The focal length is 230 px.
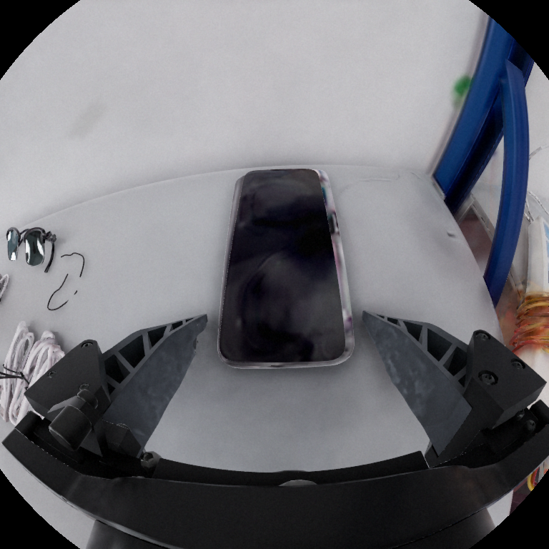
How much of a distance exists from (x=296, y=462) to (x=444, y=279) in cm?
14.9

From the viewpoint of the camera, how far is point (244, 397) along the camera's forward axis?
107 millimetres

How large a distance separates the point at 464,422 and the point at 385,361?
0.166 ft

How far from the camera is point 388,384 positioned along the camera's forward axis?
105mm

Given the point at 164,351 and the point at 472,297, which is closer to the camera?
the point at 164,351

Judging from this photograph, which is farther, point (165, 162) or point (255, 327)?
point (165, 162)

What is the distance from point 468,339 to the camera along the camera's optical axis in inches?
4.39

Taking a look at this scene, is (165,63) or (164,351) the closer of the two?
(164,351)

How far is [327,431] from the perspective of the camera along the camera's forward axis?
96mm

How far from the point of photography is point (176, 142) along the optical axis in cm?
16.1

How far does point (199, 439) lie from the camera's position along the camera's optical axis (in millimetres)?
95

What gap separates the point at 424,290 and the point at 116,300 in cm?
21.0

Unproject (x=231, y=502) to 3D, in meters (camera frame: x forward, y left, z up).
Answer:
(0.012, 0.003, -0.018)

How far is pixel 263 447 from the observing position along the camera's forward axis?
0.093m

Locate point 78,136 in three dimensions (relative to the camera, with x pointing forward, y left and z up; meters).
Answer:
(0.127, 0.176, 0.124)

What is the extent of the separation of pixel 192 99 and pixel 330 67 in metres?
0.103

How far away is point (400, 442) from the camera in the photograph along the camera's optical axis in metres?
0.088

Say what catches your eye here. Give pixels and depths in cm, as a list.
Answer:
- tied cable (21, 342): 10.1 cm
- glasses (33, 254): 14.7 cm
- phone (301, 248): 13.5 cm
